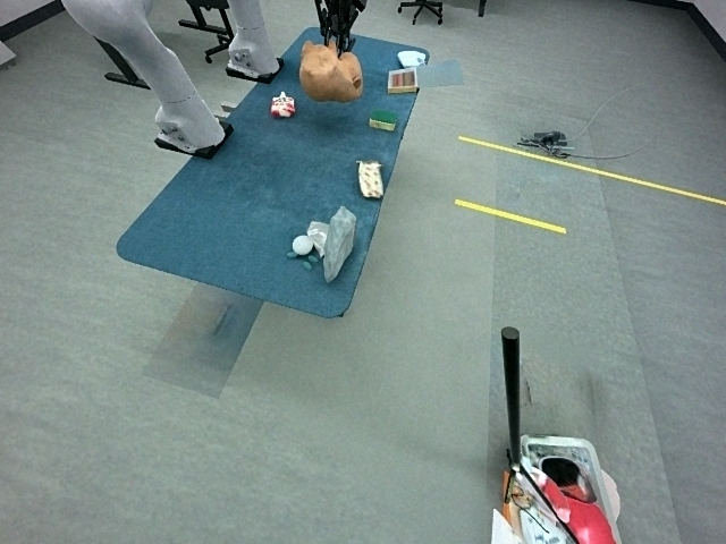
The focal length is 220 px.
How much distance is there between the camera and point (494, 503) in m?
1.012

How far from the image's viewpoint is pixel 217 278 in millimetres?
605

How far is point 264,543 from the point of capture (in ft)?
3.035

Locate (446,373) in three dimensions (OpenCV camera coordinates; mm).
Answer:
(474, 577, 1222)

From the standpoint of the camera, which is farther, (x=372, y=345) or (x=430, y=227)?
(x=430, y=227)

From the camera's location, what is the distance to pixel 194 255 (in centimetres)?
62.8

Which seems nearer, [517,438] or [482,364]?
[517,438]

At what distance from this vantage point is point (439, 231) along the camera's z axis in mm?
1596

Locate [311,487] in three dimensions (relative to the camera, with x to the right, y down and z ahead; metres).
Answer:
(-0.241, 1.008, 1.003)

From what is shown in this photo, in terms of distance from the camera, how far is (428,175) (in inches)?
71.40

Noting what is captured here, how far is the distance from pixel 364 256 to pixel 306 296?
0.206 meters

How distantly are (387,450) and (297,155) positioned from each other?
1.400 metres

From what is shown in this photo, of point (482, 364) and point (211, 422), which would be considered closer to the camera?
point (211, 422)

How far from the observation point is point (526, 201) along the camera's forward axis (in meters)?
1.754

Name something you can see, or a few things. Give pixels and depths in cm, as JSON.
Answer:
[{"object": "translucent plastic bag", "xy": [343, 231], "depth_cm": 52.8}, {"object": "tripod", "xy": [512, 408], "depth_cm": 60.5}, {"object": "cream wrapped packet", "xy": [370, 173], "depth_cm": 76.1}, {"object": "plush capybara", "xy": [345, 69], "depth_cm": 69.3}]

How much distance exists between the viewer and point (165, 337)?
1224 millimetres

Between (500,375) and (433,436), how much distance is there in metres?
0.511

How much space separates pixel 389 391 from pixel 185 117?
1431 millimetres
